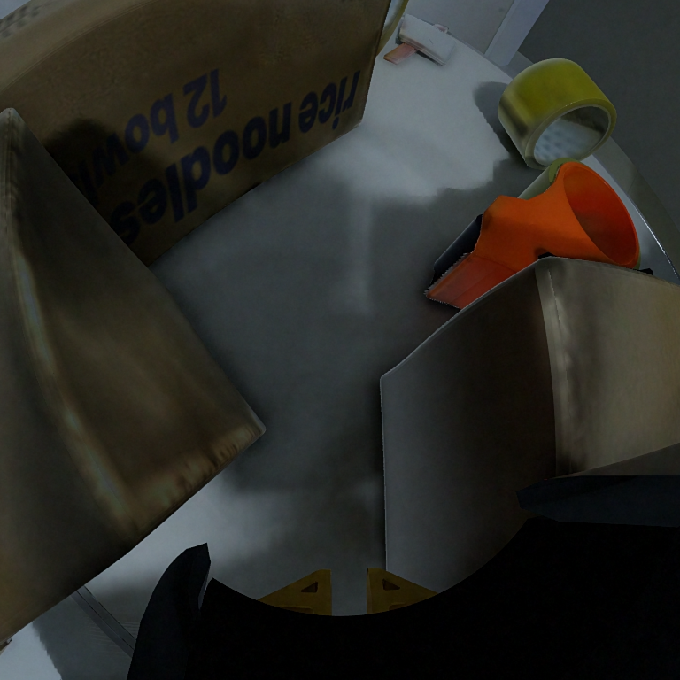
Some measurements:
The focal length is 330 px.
The spot at pixel 420,301 is how far from the yellow tape roll near 574,108?
a: 28.3 cm
b: 18.9 cm
b: 18.9 cm
The spot at pixel 377,537 is how far from the spot at pixel 130,65?
a: 47.0 cm
b: 23.1 cm
b: 23.1 cm
The spot at pixel 258,499 is how far from the spot at pixel 83,215?
a: 7.9 cm
b: 47.3 cm
c: 26.0 cm
d: 14.3 cm
d: 14.3 cm
The spot at pixel 421,91 is how far from the spot at pixel 617,295?
a: 48.8 cm
b: 27.9 cm
c: 16.0 cm
b: 27.9 cm
hey which is further back, the spot at pixel 130,65 or the yellow tape roll near 574,108
a: the spot at pixel 130,65
b: the yellow tape roll near 574,108
b: the yellow tape roll near 574,108
Can you tell how far the spot at pixel 420,301 is from the camera?
a: 9.6 cm
b: 18.5 cm
c: 2.5 cm
d: 4.9 cm
b: 18.5 cm
Distance from camera to the spot at pixel 258,499 minus distance to the spot at pixel 83,215: what is it?
a: 7.9 cm
b: 14.8 cm
c: 4.2 cm
a: 7.9 cm
What distance separates the spot at pixel 421,91 from the camera?
a: 23.2 cm
b: 42.2 cm
a: 23.2 cm
